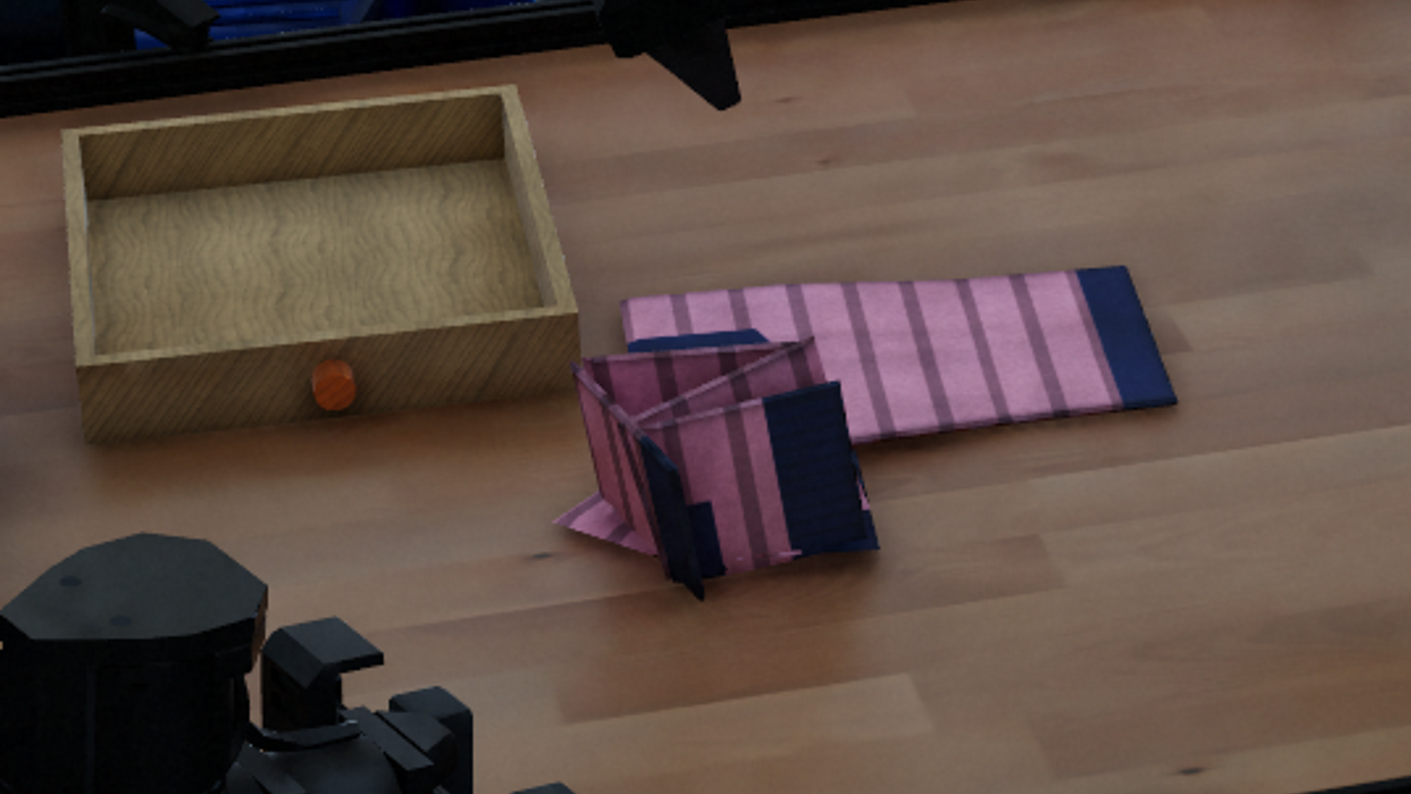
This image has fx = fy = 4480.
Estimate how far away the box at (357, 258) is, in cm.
197.4
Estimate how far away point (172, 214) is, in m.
2.111
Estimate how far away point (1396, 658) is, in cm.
175.5
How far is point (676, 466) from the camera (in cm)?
175.8
